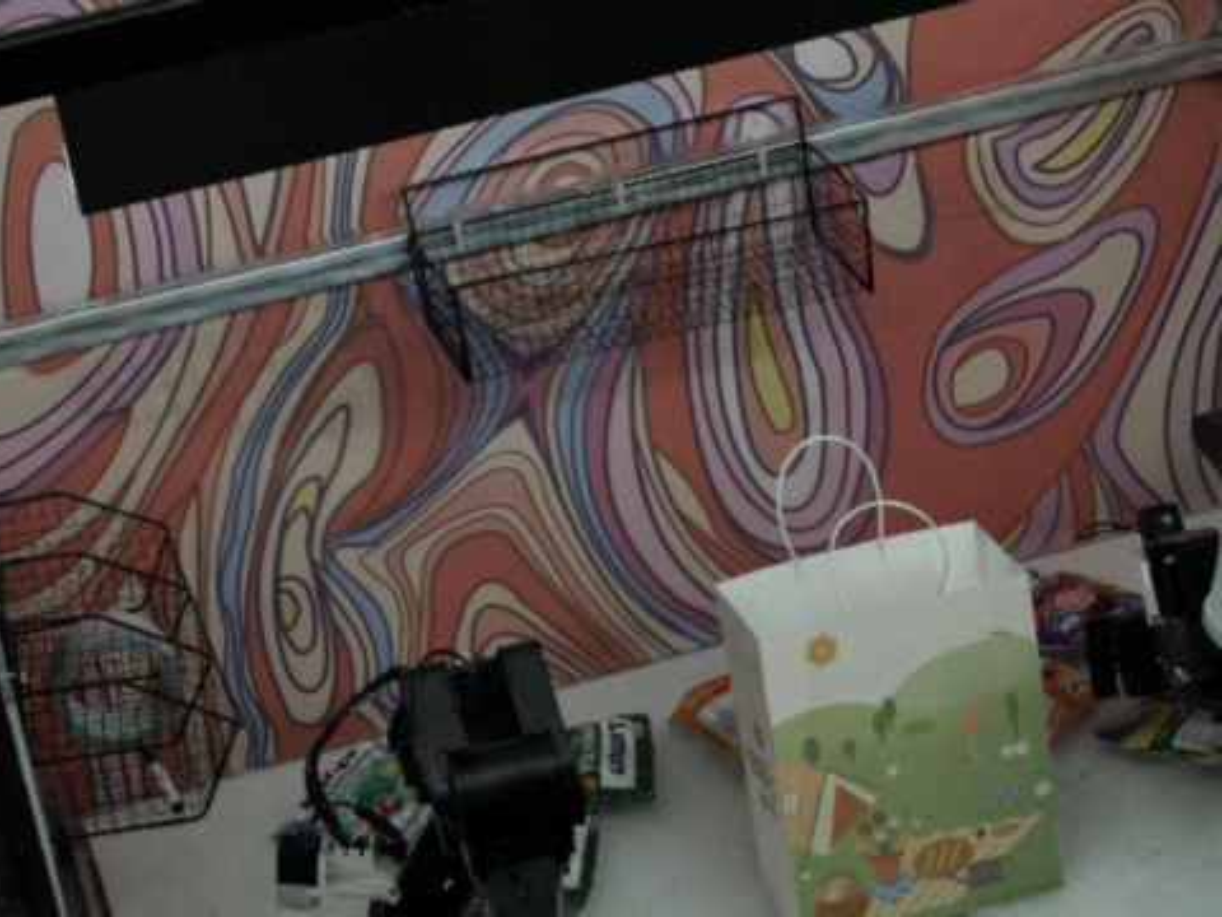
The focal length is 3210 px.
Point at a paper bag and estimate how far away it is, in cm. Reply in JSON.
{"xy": [887, 801], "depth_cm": 240.8}
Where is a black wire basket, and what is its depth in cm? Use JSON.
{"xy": [459, 362], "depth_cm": 266.8}
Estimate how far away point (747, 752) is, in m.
2.489
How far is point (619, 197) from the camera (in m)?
2.759
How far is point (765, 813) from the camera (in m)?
2.484
